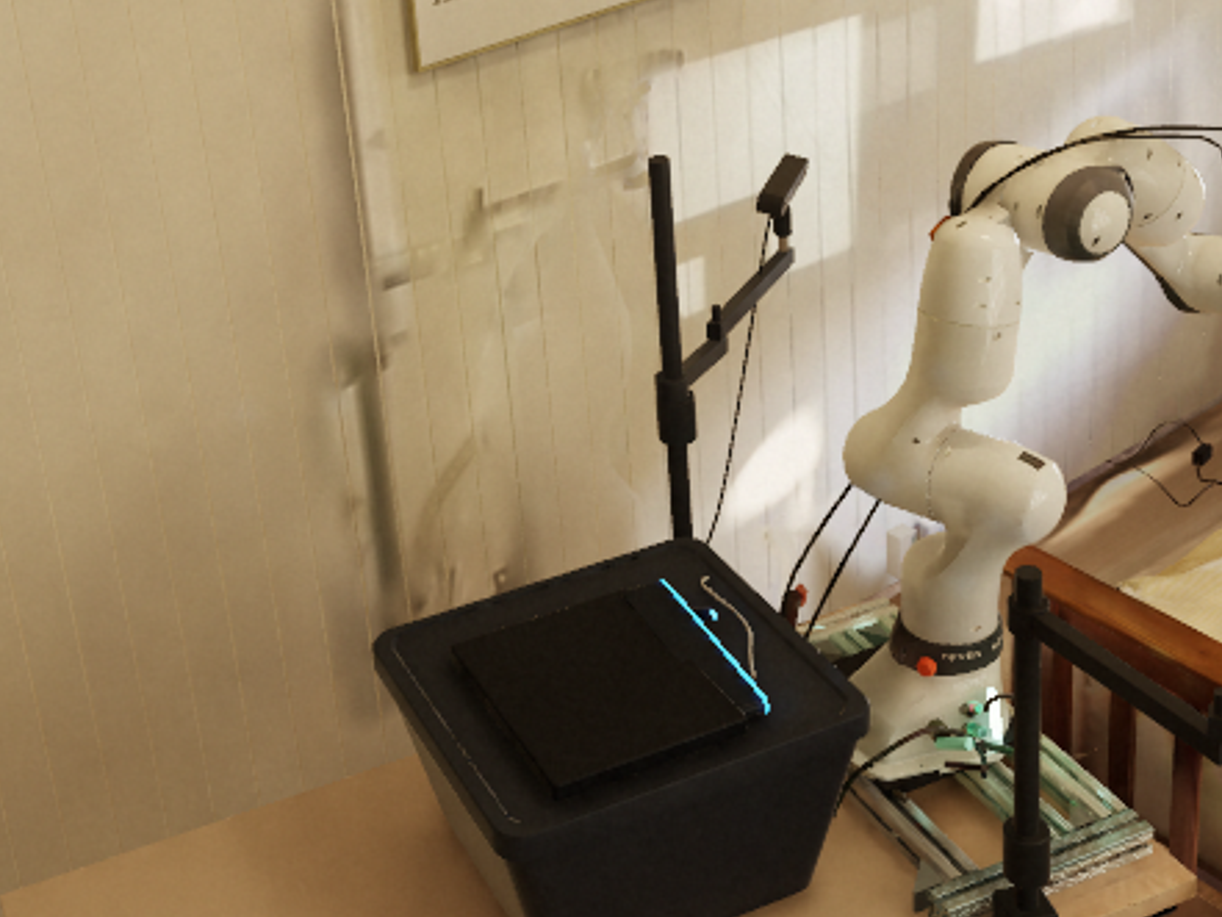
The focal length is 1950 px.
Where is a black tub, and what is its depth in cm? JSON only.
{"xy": [702, 838], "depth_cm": 203.2}
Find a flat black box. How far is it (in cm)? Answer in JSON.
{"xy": [677, 696], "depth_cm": 206.8}
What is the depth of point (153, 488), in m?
2.871
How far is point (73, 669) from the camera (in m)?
2.867
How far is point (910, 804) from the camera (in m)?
2.209
